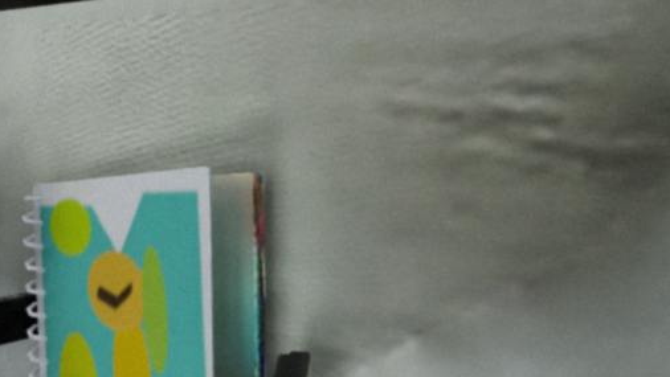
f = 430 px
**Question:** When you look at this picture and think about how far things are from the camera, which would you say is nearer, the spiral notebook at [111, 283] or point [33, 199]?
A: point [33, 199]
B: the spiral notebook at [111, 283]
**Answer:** B

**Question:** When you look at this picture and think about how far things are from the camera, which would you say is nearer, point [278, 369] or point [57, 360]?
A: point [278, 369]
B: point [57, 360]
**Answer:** A

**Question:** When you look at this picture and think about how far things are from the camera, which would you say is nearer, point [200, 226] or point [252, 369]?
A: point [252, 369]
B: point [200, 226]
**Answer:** B

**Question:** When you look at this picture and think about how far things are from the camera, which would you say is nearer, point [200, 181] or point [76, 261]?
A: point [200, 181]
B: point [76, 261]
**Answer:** A

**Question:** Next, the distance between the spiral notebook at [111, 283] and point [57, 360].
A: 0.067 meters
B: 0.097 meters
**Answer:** A

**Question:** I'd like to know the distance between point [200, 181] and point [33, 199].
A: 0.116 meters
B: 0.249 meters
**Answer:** A

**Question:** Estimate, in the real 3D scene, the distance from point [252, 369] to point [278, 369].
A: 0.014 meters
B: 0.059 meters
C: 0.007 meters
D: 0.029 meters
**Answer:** D

